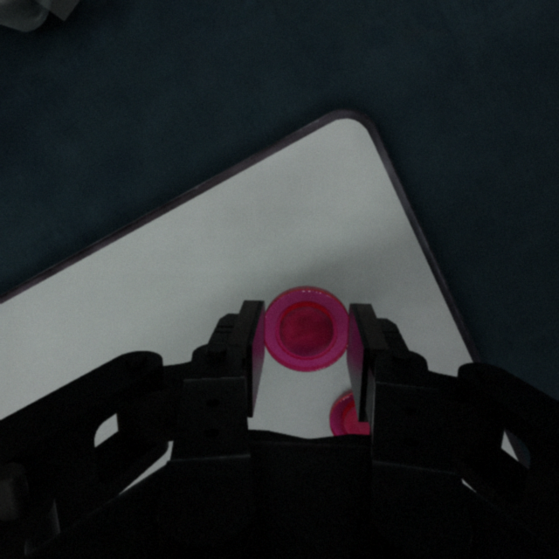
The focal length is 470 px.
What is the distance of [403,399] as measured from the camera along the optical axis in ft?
0.284

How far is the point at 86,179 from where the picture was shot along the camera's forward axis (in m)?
0.187

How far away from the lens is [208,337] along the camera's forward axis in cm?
19.9

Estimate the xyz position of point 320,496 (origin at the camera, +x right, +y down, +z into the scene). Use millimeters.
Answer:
(6, 33, 71)

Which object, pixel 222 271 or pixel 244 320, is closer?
pixel 244 320

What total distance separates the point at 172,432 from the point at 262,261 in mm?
90

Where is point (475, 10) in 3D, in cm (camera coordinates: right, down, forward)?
(6.9, -9.4, 16.3)

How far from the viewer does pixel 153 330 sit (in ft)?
0.653

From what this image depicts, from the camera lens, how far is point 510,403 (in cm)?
9.5

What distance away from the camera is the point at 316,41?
16.8 centimetres

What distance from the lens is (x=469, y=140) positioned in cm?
17.6

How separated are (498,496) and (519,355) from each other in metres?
0.118

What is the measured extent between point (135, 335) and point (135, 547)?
145 mm

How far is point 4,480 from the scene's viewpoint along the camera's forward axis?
73 mm

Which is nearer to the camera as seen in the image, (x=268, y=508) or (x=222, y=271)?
(x=268, y=508)

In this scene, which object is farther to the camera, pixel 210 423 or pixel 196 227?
pixel 196 227

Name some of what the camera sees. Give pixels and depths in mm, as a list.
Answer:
- pink round magnet (308, 314): 153 mm

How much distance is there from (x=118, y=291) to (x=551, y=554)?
171 mm
